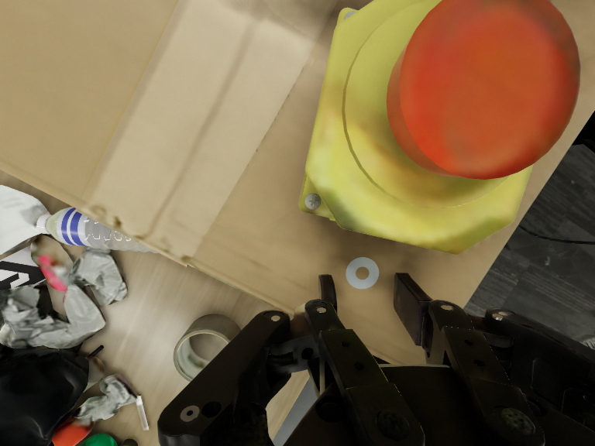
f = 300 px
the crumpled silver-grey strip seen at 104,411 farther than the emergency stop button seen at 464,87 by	39.9 cm.
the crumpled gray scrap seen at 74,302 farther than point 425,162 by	36.5 cm.
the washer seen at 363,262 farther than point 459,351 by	8.1 cm.
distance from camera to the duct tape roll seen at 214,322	42.8 cm.
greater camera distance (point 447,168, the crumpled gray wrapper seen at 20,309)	The crumpled gray wrapper seen at 20,309.
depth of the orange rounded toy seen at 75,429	45.0 cm.
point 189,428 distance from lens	7.2 cm.
